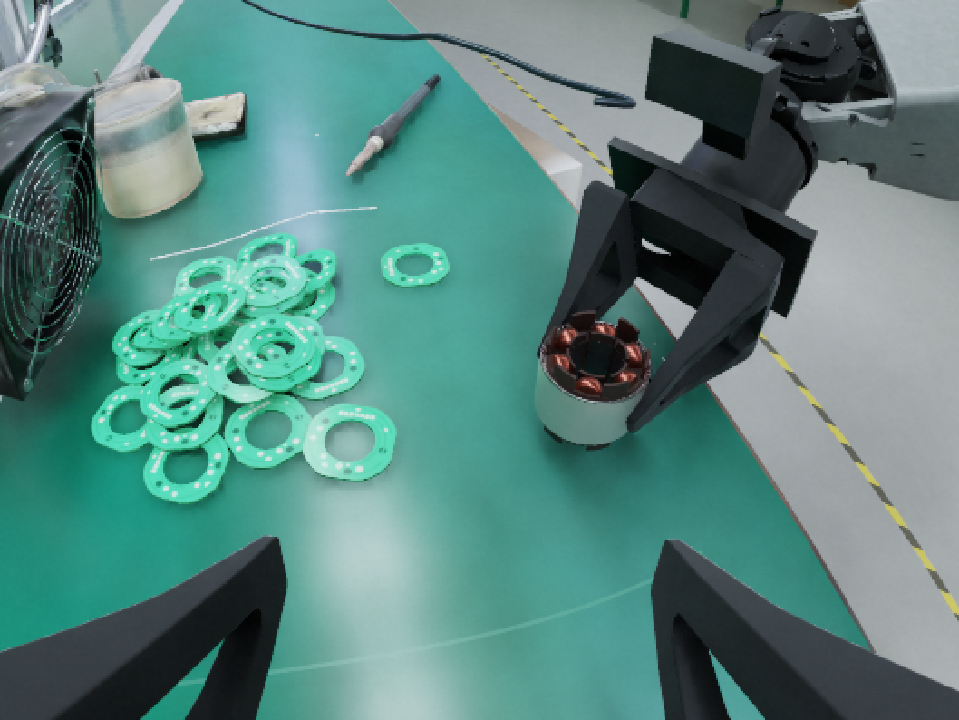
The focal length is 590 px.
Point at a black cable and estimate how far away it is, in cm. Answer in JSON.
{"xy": [626, 100], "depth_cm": 33.2}
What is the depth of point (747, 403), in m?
1.181
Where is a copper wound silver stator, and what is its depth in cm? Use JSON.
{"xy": [591, 370], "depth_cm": 24.7}
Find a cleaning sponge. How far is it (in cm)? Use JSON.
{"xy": [211, 111], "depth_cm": 51.6}
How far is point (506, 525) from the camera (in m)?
0.229
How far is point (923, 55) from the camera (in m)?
0.210
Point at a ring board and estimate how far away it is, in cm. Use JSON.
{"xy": [249, 332], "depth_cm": 29.3}
